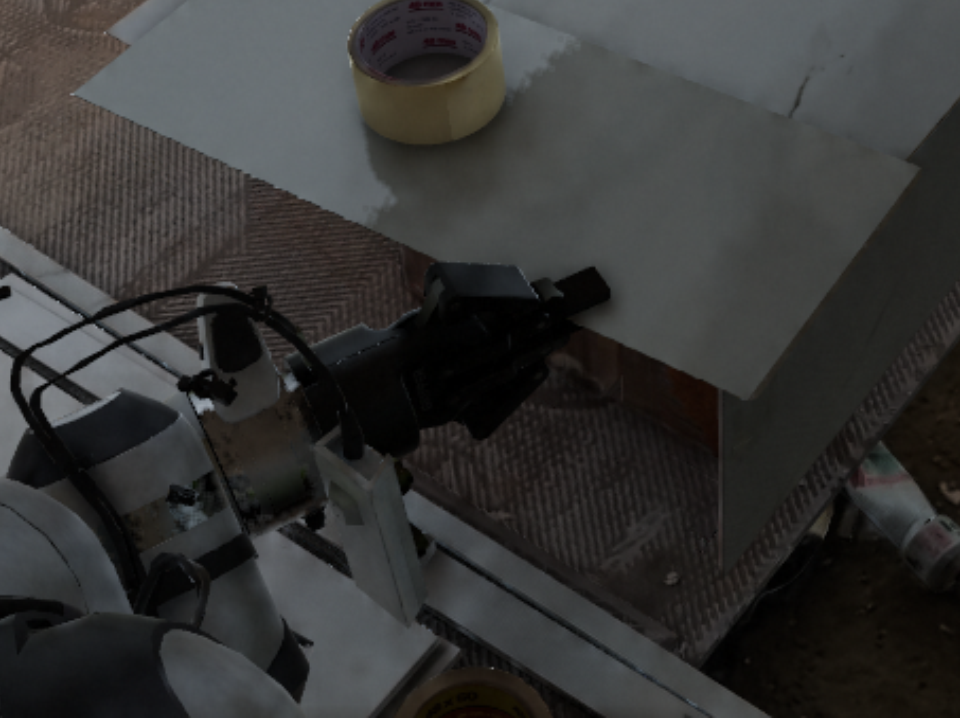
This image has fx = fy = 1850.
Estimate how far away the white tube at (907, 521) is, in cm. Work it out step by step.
Physical size: about 6.6 cm
Edges: (890, 538), (928, 501)
Apparent size = sqrt((928 - 890)^2 + (538 - 501)^2) = 53 px
Depth = focal length * physical size / apparent size = 1850 * 6.6 / 53 = 230.4 cm
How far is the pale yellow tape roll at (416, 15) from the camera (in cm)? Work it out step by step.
Physical size: about 9.0 cm
Edges: (352, 76), (501, 57)
Apparent size = sqrt((501 - 352)^2 + (76 - 57)^2) = 150 px
Depth = focal length * physical size / apparent size = 1850 * 9.0 / 150 = 111.0 cm
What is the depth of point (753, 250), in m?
1.039
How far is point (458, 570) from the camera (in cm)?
125.9
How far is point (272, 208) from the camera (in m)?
1.504
